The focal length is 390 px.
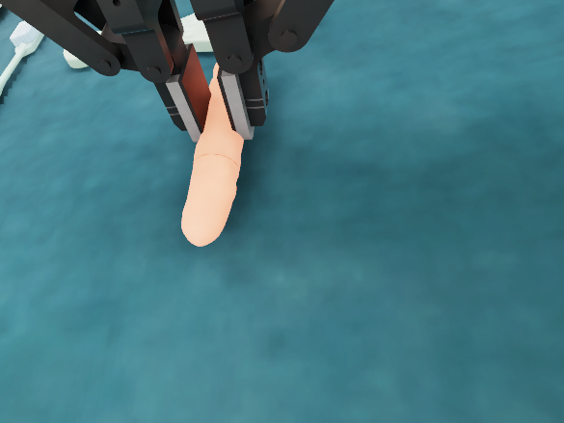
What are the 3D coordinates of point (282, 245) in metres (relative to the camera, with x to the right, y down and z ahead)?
(-0.004, 0.012, 0.162)

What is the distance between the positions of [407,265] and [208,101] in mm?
98

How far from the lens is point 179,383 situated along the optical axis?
13.8 centimetres

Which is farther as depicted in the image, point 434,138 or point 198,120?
point 434,138

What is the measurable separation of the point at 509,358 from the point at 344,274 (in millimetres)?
48

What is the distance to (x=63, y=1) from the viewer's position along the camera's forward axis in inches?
4.38

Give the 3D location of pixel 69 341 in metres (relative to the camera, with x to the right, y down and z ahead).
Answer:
(-0.087, 0.053, 0.146)

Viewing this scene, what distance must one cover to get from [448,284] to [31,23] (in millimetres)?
164

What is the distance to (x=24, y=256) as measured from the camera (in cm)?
16.7

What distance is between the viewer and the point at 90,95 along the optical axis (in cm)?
22.2

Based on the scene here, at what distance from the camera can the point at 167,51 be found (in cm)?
12.6

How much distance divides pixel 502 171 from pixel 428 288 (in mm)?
54

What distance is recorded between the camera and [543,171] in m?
0.170

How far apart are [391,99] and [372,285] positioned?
8.8 cm

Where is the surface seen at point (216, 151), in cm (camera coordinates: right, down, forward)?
(-2.8, -2.4, 15.2)

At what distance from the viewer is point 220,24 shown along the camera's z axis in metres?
0.115

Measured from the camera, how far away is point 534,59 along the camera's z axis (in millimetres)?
197

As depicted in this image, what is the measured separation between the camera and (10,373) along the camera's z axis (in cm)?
14.0

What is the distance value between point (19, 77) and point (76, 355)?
217 mm
